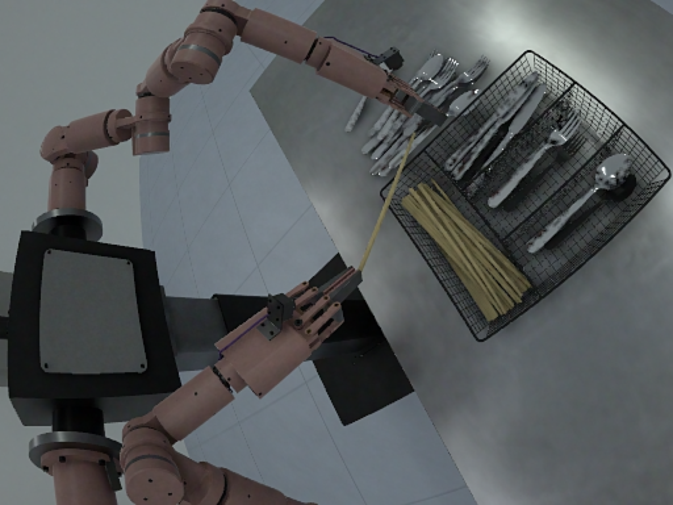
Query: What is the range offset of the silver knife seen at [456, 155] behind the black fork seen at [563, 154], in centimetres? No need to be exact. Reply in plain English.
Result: Roughly 10 centimetres farther from the camera.
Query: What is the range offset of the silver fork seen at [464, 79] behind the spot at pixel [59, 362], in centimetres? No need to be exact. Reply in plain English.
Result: Roughly 13 centimetres farther from the camera.
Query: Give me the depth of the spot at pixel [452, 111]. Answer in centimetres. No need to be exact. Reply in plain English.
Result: That's 44 centimetres.
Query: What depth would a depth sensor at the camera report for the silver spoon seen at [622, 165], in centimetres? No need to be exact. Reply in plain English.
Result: It's roughly 29 centimetres from the lens.
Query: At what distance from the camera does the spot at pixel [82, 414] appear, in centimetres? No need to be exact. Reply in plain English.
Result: 32 centimetres from the camera.
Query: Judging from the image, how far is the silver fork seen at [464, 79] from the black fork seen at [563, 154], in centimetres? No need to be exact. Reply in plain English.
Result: They're about 20 centimetres apart.
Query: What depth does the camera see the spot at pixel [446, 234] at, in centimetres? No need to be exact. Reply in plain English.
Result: About 42 centimetres.
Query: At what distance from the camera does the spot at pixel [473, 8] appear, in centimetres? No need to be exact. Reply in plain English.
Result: It's 45 centimetres away.
